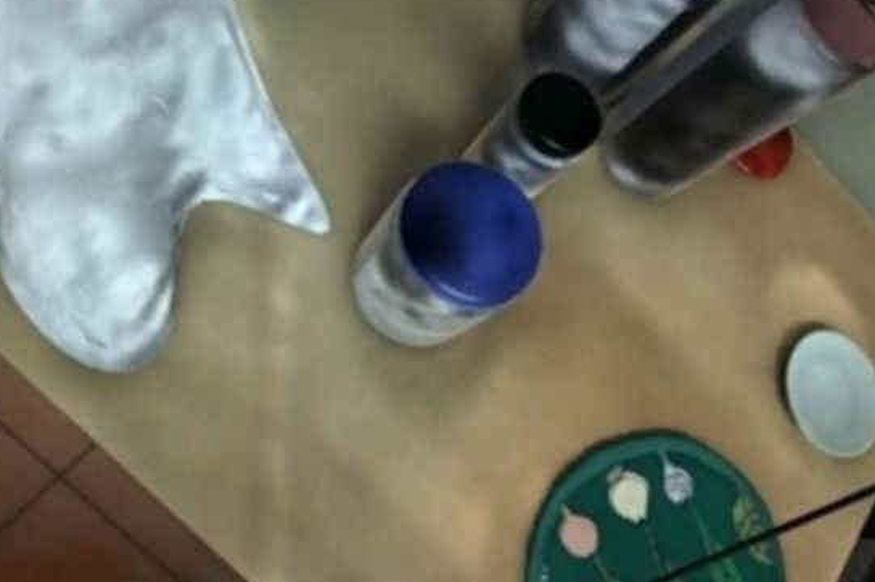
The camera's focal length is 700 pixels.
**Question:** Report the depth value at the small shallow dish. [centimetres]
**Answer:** 53.8

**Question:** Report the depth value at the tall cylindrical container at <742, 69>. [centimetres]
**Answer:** 38.4

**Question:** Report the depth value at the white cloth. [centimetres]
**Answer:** 38.4

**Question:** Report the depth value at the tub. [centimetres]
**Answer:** 32.9

